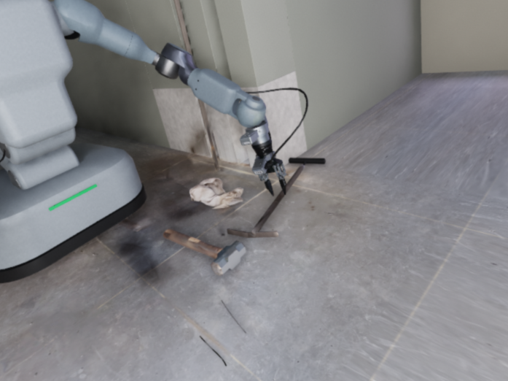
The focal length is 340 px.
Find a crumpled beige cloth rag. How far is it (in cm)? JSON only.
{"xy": [215, 194], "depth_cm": 125.4}
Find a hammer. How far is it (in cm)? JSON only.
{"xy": [225, 263], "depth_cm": 89.2}
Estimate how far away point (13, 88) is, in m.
0.898
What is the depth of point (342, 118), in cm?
168.9
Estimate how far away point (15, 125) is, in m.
0.917
